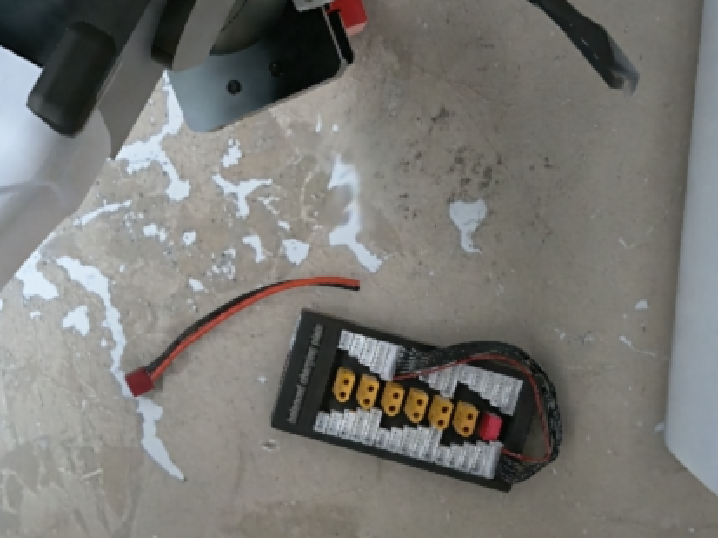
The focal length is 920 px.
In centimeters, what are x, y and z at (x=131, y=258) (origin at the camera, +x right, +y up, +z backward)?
(-12.6, 0.6, -50.1)

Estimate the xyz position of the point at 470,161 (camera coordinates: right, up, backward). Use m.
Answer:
(0.061, 0.059, -0.518)

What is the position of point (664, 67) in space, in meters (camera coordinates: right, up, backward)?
(0.167, 0.111, -0.527)

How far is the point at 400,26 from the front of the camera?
509 millimetres

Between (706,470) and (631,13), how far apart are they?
246mm

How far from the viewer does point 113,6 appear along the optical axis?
167 millimetres

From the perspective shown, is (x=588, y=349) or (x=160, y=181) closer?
(x=160, y=181)

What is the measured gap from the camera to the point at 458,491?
53.0 cm

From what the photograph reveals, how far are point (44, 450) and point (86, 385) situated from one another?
0.04 m

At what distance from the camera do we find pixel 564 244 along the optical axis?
527mm

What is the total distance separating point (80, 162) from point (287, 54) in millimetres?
177

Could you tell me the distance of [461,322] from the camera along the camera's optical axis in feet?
1.72

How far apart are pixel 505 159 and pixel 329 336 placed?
139 mm

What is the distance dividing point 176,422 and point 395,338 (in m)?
0.13

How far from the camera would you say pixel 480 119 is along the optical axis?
0.52 metres

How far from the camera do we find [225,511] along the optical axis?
1.693 ft

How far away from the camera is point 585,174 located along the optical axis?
0.53 metres

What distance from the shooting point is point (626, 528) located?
54.2 cm

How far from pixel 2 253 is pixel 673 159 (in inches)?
17.09
